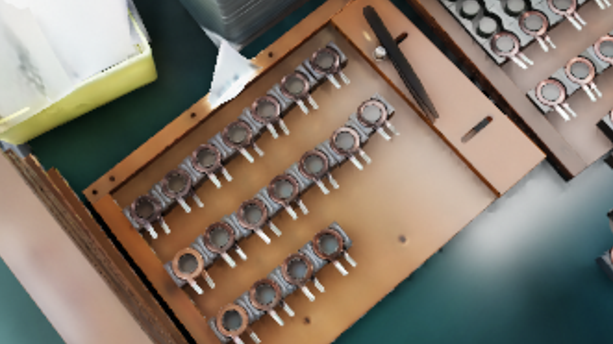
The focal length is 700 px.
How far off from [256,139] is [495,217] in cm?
21.0

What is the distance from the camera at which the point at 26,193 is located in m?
0.518

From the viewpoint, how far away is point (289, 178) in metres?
0.577

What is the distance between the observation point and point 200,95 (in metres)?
0.627

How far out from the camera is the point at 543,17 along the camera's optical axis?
2.007 feet

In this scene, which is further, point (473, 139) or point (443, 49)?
point (443, 49)

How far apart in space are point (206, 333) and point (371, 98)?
235 mm

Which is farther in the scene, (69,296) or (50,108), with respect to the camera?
(50,108)

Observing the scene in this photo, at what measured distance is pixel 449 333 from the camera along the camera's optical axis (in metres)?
0.567

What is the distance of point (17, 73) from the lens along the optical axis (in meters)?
0.566

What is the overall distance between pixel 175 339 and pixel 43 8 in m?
0.294

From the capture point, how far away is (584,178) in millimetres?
597

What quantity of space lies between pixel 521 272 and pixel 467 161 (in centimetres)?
10.0

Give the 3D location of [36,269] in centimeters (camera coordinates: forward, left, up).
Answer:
(50.3, 19.6, -7.0)

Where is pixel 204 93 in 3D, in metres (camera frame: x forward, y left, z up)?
(0.628, 0.092, 0.071)

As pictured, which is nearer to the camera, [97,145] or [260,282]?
[260,282]

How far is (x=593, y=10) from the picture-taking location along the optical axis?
0.627 meters

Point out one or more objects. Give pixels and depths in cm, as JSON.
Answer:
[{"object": "white papers", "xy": [69, 12], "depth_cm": 57.6}, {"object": "copper coil core", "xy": [278, 195], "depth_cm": 57.2}]
